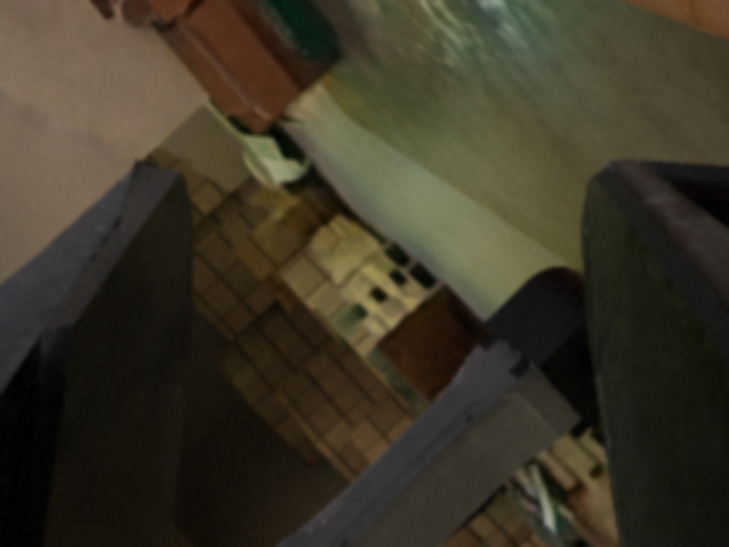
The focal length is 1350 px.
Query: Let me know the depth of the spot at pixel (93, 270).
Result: 0.106 m
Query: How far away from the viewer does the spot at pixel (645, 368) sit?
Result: 0.116 m
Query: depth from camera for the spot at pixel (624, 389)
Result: 0.127 m
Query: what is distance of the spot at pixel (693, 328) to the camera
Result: 0.098 m
